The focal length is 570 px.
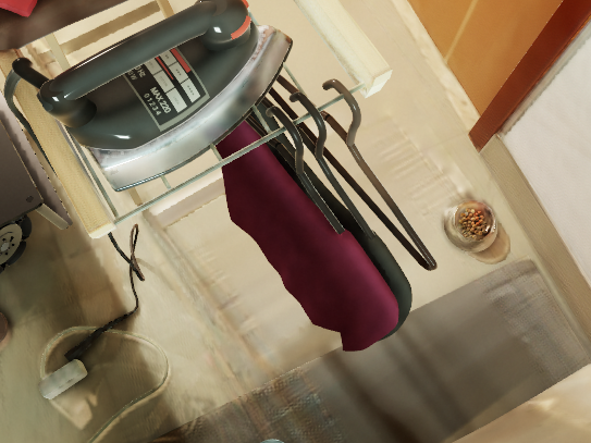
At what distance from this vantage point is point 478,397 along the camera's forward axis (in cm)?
135.1

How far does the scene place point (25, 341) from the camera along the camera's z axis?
1392 millimetres

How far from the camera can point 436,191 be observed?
4.964 ft

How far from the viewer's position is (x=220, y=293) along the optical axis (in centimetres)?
142.8

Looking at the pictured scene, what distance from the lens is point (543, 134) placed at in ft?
4.08

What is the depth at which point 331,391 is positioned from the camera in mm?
1354

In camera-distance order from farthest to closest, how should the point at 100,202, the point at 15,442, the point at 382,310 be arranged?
the point at 15,442 > the point at 382,310 > the point at 100,202

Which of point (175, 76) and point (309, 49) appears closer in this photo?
point (175, 76)

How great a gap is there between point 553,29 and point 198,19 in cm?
83.8

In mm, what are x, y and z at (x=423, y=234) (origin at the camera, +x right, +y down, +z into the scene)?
(338, 34, 1477)

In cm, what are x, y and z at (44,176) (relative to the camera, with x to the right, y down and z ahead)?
(-57.0, -10.2, 135.0)

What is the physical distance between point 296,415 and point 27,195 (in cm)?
74.7

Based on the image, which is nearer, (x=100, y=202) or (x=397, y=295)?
(x=100, y=202)

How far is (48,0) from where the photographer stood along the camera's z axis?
0.56m

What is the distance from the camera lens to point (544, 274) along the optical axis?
1.45 metres

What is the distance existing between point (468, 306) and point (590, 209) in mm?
385

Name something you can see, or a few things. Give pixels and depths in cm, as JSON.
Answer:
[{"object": "black iron cord", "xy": [82, 347], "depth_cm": 136.5}, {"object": "maroon garment", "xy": [362, 303], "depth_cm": 73.0}, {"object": "dark clothes hanger", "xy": [362, 164], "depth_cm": 66.3}]

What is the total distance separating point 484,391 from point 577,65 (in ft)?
2.55
